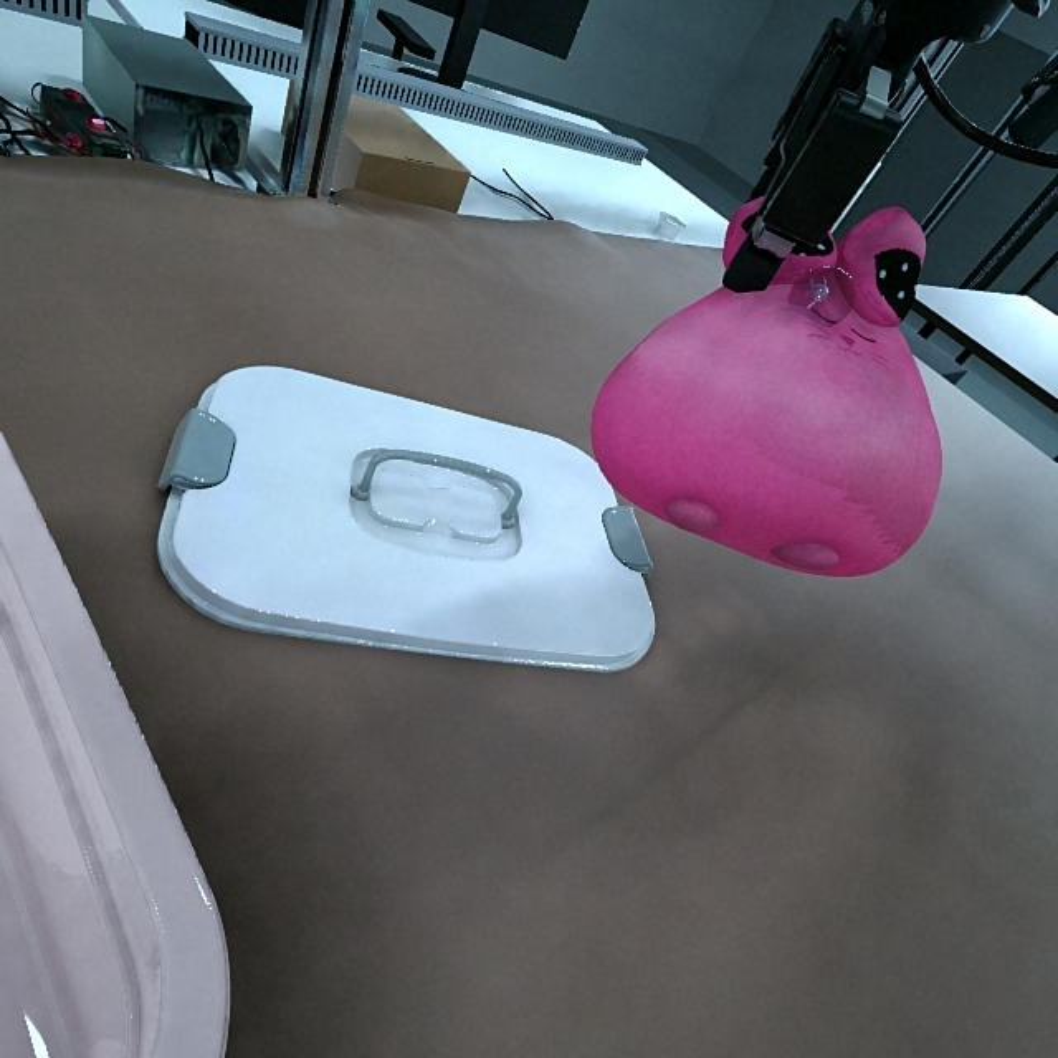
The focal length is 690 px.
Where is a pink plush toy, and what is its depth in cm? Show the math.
Pixel: (845, 473)
Endpoints: (592, 414), (925, 387)
Size in pixels = √((925 - 592)² + (414 - 387)²) = 334 px
Actual size ≈ 16.9 cm
Distance = focal length × actual size / size in pixels = 690 × 16.9 / 334 = 34.9 cm
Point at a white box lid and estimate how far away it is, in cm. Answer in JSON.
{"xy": [506, 521], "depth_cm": 50.9}
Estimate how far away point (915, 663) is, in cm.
62.1
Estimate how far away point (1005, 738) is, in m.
0.597
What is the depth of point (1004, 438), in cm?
128.0
